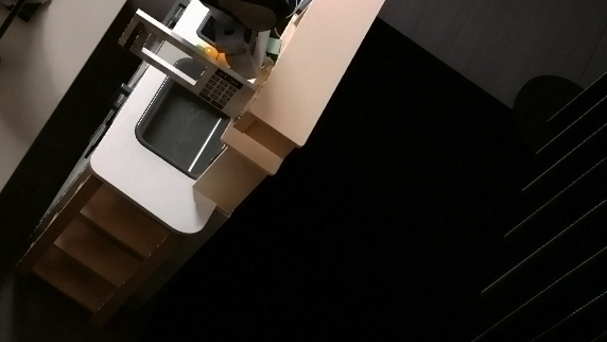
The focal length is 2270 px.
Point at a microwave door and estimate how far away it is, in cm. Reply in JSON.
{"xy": [149, 47], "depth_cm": 427.9}
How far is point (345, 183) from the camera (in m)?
5.327
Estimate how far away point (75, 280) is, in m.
4.896
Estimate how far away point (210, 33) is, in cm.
469.3
